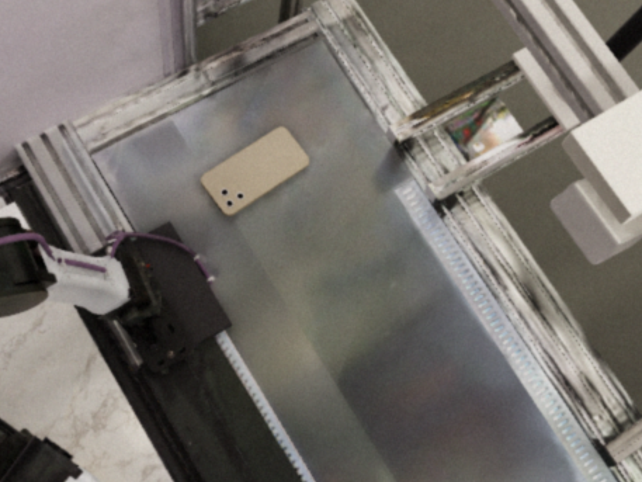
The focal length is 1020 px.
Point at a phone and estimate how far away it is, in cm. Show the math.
Position in the image: (231, 189)
Endpoints: (212, 199), (297, 143)
Apparent size = √((297 - 212)² + (199 - 143)²) = 102 px
Actual size ≈ 16.0 cm
Depth = focal length × actual size / apparent size = 1020 × 16.0 / 102 = 160.0 cm
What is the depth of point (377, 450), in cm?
145.1
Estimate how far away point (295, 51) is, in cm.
164.3
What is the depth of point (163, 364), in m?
1.432
